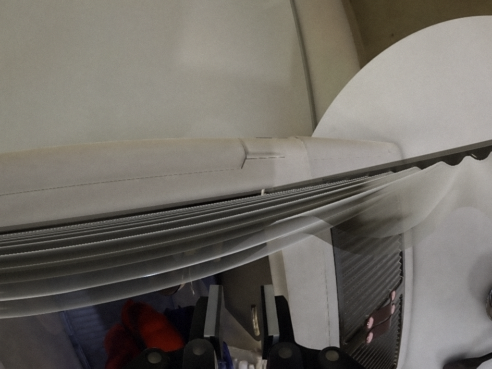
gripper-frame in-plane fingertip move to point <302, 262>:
0.046m right, 0.017m down.
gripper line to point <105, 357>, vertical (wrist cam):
0.276m down.
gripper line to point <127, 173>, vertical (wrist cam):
0.066m up.
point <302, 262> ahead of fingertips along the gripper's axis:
0.050m.
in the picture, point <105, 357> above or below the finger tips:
Below.
